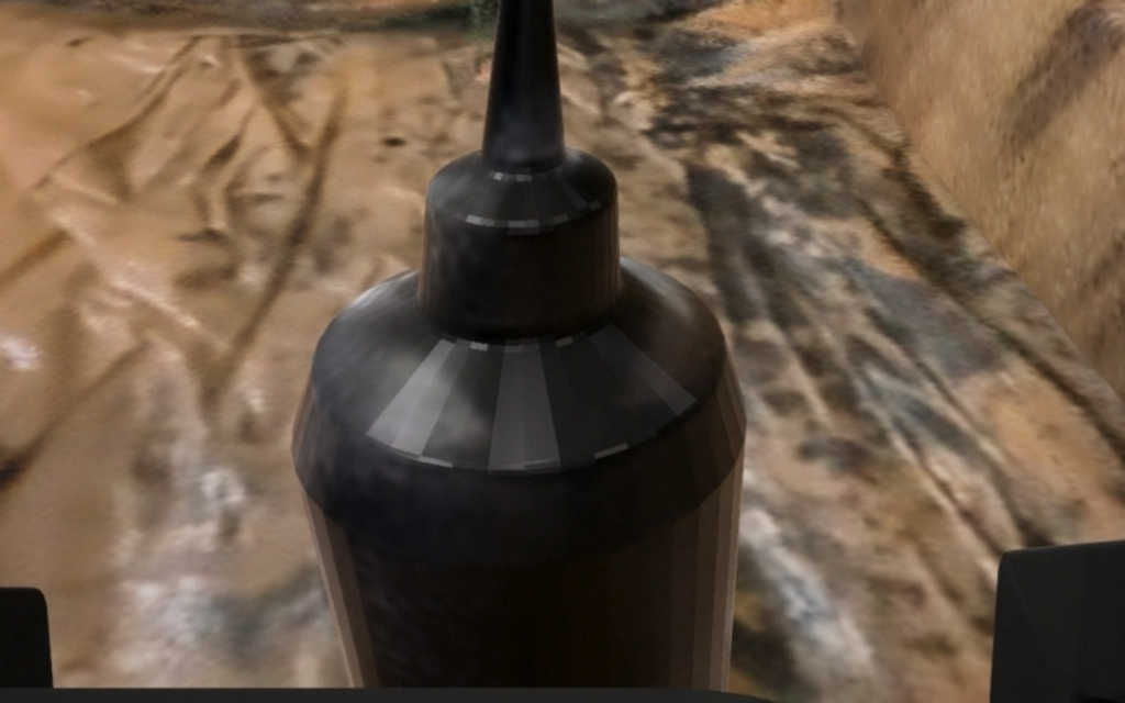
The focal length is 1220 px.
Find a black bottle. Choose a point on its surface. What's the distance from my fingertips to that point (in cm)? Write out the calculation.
Where the fingertips would meet: pixel (522, 651), depth: about 9.7 cm
Black bottle: pixel (535, 486), depth: about 11.9 cm
Ahead = object depth - fingertip depth = 11.9 - 9.7 = 2.2 cm
Right of the fingertips: about 0.1 cm
Down from the fingertips: about -1.1 cm
Distance = sqrt(ahead^2 + right^2 + down^2) = sqrt(2.2^2 + 0.1^2 + (-1.1)^2) = 2.5 cm
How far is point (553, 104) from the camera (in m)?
0.117
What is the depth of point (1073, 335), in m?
0.327
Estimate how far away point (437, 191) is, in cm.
12.2
